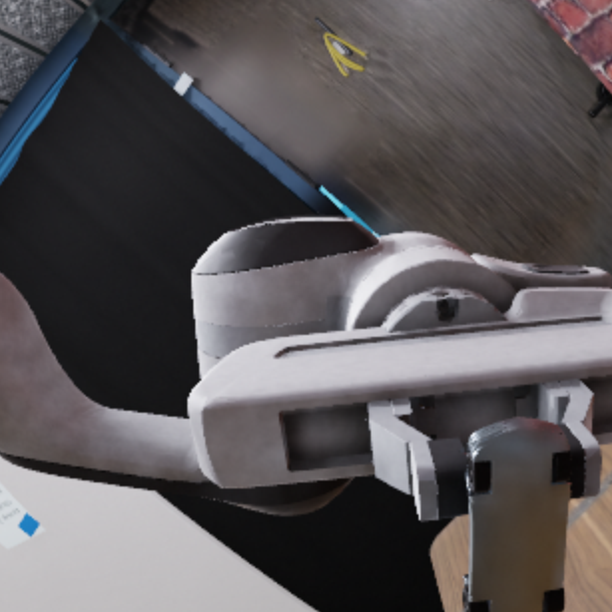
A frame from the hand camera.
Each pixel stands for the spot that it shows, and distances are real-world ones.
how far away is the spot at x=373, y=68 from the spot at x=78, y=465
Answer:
5.7ft
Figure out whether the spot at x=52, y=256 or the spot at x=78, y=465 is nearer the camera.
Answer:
the spot at x=78, y=465
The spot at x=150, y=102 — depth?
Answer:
5.9ft
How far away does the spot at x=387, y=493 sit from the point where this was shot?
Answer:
6.5ft
